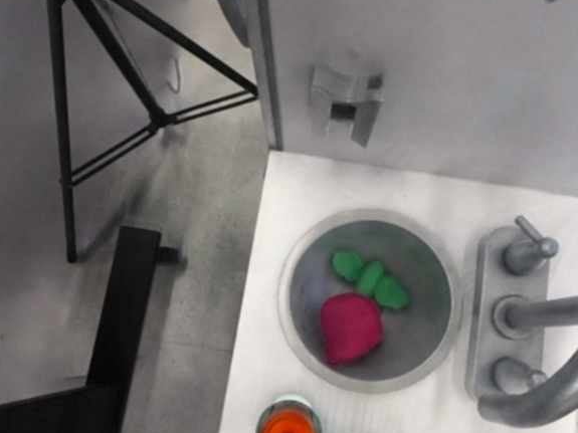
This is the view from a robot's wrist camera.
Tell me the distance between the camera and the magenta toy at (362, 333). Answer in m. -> 0.380 meters
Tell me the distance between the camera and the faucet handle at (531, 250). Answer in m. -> 0.335 meters
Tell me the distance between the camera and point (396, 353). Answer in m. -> 0.398 meters
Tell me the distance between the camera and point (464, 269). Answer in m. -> 0.383 meters
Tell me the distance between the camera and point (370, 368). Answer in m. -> 0.387 meters
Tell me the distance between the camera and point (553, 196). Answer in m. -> 0.399 meters
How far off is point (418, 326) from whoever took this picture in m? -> 0.405 meters
